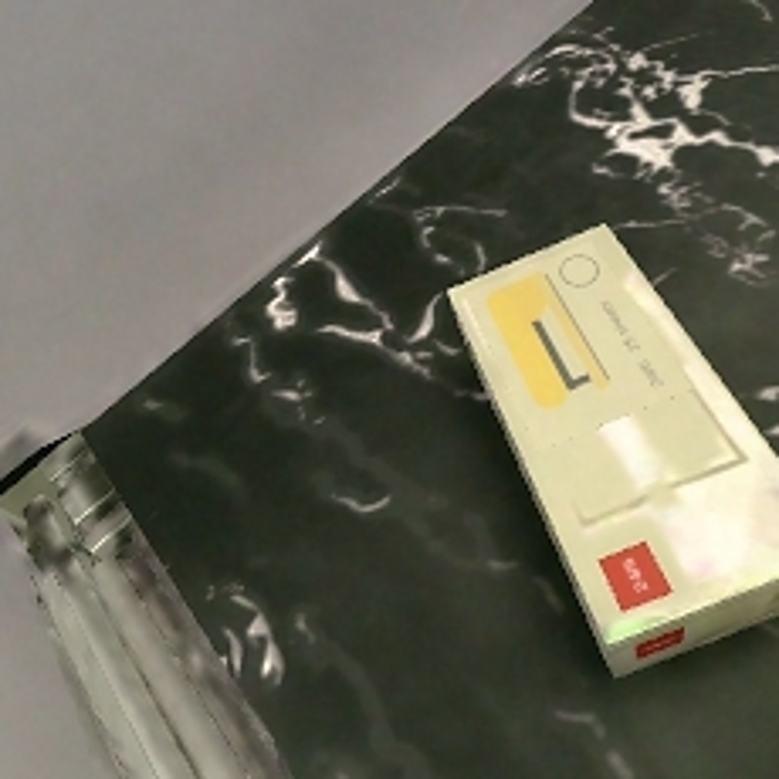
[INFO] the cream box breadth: 0.054 meters
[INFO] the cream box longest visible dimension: 0.114 meters
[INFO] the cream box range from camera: 0.145 meters
